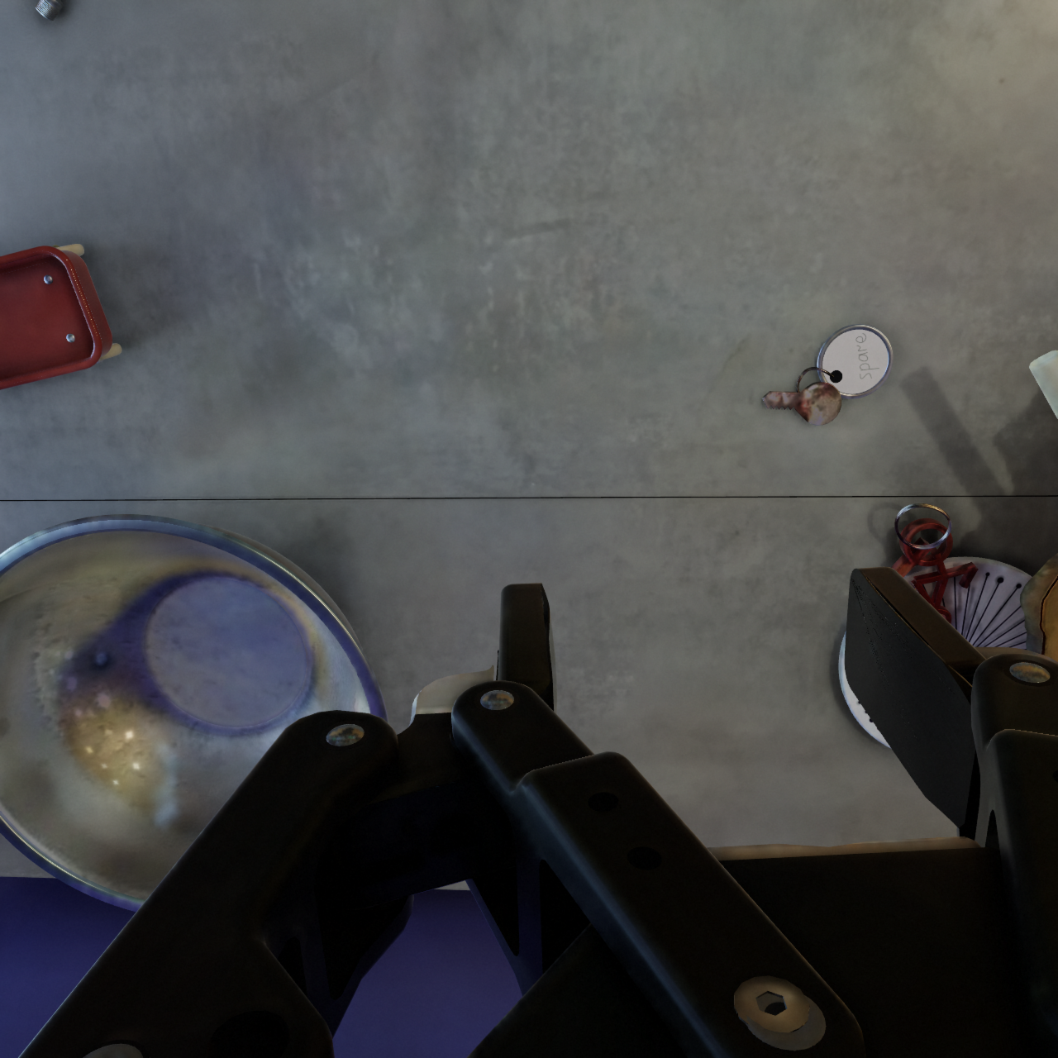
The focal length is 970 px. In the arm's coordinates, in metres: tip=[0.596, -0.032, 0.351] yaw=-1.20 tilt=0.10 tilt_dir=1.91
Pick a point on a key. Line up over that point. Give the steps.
Key: at (870, 360)
Spot straight below the gripper: (642, 355)
Gap right in the picture ≈ 0.096 m
Gap up in the picture ≈ -0.004 m
Picture right, in the arm's axes = (cos(yaw), sin(yaw)) = (cos(-1.20), sin(-1.20)) = (0.362, -0.932)
Picture up, in the arm's axes = (-sin(yaw), cos(yaw)) = (0.932, 0.362)
Move = gap right × picture right + gap up × picture up = 0.096 × (0.362, -0.932) + (-0.004) × (0.932, 0.362) = (0.031, -0.091) m
New position = tip + move = (0.596, -0.032) + (0.031, -0.091) = (0.627, -0.123) m
Length of the move = √(0.031² + (-0.091)²) = 0.096 m
Lined up to begin with (within 0.02 m)? 0.096 ≥ 0.02, so no
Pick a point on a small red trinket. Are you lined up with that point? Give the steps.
Small red trinket: at (910, 557)
Spot straight below the gripper: (642, 355)
Gap right in the picture ≈ 0.117 m
Gap up in the picture ≈ -0.091 m
Picture right, in the arm's axes = (cos(yaw), sin(yaw)) = (cos(-1.20), sin(-1.20)) = (0.362, -0.932)
Picture up, in the arm's axes = (-sin(yaw), cos(yaw)) = (0.932, 0.362)
Move = gap right × picture right + gap up × picture up = 0.117 × (0.362, -0.932) + (-0.091) × (0.932, 0.362) = (-0.042, -0.142) m
New position = tip + move = (0.596, -0.032) + (-0.042, -0.142) = (0.554, -0.174) m
Length of the move = √((-0.042)² + (-0.142)²) = 0.148 m
Lined up (within 0.02 m)? 0.148 ≥ 0.02, so no
